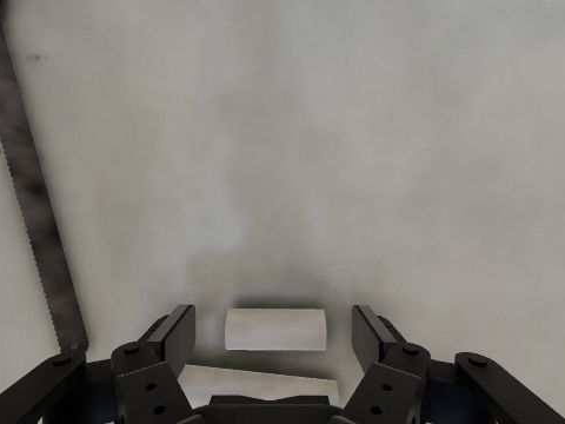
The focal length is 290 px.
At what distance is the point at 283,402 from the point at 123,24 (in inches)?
6.94

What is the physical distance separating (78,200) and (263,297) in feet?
0.356

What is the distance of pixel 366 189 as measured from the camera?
0.497ft

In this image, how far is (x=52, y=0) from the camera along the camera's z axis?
0.143 metres

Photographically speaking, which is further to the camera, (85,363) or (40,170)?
(40,170)

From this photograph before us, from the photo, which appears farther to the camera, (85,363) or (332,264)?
(332,264)

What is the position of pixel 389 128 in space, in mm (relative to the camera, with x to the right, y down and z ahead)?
(54, -42, 149)

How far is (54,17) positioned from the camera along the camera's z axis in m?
0.143

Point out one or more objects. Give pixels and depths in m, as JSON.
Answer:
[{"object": "cloth-wrapped hacksaw blade", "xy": [53, 272], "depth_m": 0.147}, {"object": "short white pipe segment", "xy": [265, 332], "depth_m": 0.138}]

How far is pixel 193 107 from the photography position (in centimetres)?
14.7

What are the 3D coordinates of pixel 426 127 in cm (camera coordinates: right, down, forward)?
(7.3, -4.3, 14.9)

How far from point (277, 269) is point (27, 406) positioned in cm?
10.4

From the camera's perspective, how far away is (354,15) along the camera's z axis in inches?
5.69

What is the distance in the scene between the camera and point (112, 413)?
8.9 cm

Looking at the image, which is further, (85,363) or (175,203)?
(175,203)

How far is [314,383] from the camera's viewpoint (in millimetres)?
148

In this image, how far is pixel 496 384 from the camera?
3.16 inches

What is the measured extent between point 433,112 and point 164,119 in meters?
0.137
